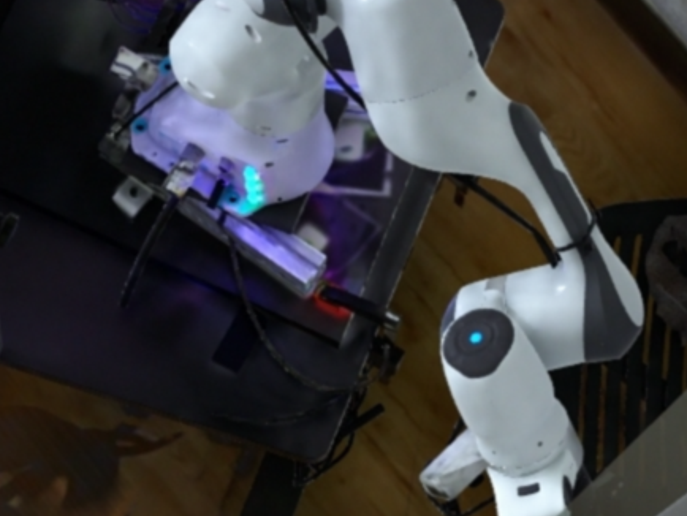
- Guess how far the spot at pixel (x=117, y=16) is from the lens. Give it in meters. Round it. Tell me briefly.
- Estimated at 3.9 m.
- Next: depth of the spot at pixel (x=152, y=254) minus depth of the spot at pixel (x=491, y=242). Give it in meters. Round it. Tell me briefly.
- About -0.8 m.
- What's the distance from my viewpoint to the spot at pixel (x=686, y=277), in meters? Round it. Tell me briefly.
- 4.1 m from the camera.
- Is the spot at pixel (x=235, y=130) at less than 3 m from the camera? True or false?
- False.
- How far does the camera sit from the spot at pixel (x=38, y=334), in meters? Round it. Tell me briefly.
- Looks like 3.8 m.
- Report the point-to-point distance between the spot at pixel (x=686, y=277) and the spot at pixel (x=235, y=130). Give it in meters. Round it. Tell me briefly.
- Estimated: 0.7 m.
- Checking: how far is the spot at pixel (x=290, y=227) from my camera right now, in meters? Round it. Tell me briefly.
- That's 3.8 m.
